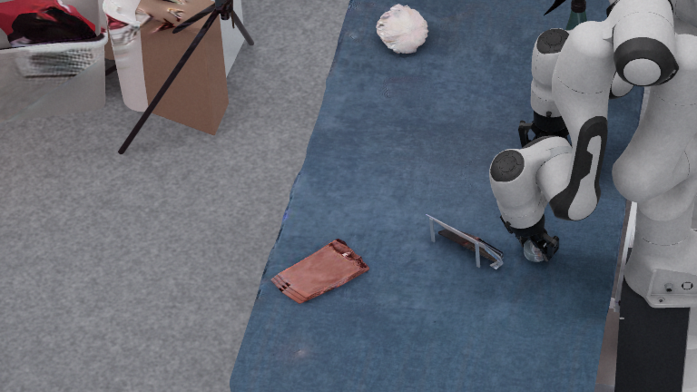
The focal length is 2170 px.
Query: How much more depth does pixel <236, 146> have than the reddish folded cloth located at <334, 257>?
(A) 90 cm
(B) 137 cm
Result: B
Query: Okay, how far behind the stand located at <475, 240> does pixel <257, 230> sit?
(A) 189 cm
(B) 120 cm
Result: B
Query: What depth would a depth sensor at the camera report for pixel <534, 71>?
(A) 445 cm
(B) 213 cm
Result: A
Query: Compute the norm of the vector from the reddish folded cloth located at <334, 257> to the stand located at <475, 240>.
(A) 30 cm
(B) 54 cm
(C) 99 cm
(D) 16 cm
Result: A
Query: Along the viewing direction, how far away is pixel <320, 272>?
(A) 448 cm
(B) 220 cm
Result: A
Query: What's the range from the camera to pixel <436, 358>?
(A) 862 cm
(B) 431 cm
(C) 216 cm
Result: B
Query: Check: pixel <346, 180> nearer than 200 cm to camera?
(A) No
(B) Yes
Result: A
